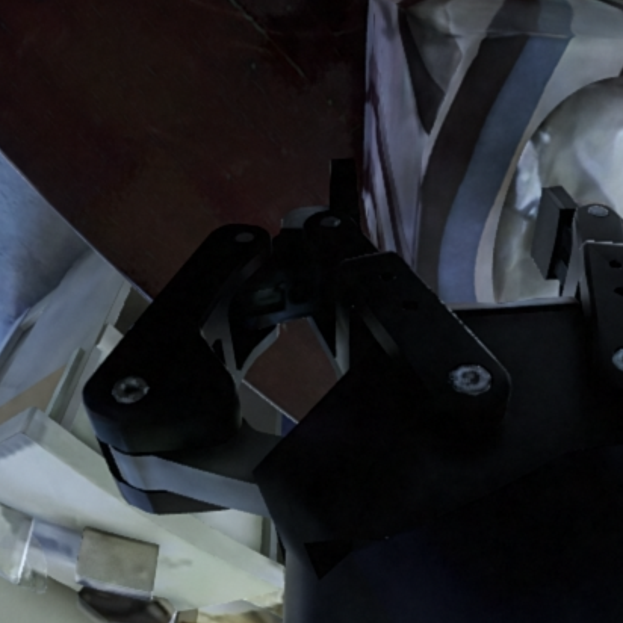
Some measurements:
Is the distance from the camera to the surface at (557, 350) smaller than the distance from the camera to the surface at (115, 67)? Yes or no?
Answer:
Yes.
By how much does the camera's distance to the surface at (407, 106) exceed its distance to the surface at (386, 590)? Round it.
Answer:
10 cm.
Quick one: depth of the surface at (560, 433)? Round it.
Answer:
7 cm.
In this picture, how far from the camera is the surface at (536, 191)? Round it.
Answer:
14 cm.
How far does the camera sit from the surface at (280, 328)? Round it.
Answer:
33 cm.
Judging from the image, how far is the surface at (560, 433) from the surface at (557, 350)? Round it.
Answer:
2 cm.
